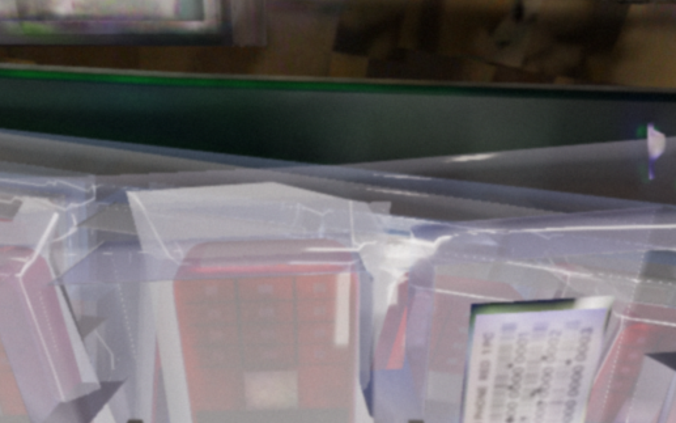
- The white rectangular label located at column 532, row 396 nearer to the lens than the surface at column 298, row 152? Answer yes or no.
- yes
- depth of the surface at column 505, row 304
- 12.0 cm
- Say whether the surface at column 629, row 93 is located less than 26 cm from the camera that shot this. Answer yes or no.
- yes
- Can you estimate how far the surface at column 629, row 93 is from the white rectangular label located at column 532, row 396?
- 12.3 cm
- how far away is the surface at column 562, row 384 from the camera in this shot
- 13.5 cm
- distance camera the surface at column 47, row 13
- 26.3 cm
